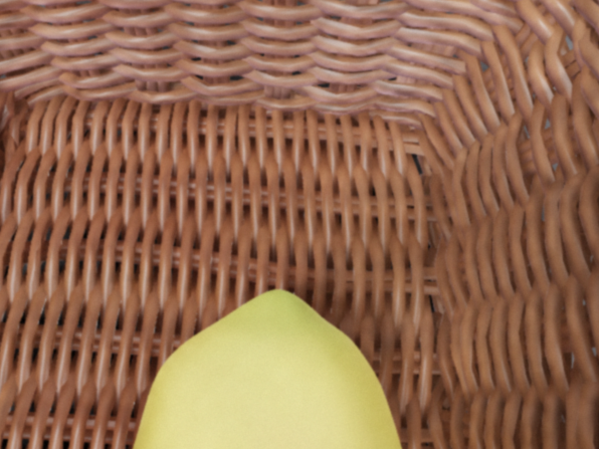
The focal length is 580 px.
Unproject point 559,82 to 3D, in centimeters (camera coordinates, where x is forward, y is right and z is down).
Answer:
(13.2, 5.9, -3.2)

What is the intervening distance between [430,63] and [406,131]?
26 millimetres

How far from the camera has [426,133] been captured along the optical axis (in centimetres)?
16.8

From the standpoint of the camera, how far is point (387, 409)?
0.11 m

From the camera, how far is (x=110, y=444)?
149mm

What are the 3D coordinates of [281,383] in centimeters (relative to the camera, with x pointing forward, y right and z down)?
(10.0, -0.3, 2.7)

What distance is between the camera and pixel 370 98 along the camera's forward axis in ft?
0.55

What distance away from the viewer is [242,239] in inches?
6.30

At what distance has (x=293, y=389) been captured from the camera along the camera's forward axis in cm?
10.0

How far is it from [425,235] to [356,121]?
0.04 meters

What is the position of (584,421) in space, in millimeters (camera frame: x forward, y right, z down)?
(111, 54, 37)

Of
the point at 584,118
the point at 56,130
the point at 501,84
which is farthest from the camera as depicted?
the point at 56,130

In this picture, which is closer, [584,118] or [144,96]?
[584,118]

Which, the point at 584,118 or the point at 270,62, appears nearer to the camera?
the point at 584,118

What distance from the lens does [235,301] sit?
0.16 meters

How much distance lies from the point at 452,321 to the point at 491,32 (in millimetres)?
75

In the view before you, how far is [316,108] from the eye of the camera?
0.17 meters

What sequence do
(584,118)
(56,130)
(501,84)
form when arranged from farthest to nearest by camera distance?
(56,130)
(501,84)
(584,118)

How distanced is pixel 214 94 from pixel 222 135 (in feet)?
0.04

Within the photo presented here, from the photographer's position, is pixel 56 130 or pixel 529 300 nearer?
pixel 529 300

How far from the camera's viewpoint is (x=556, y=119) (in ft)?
0.43

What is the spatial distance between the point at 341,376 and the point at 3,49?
0.430 ft
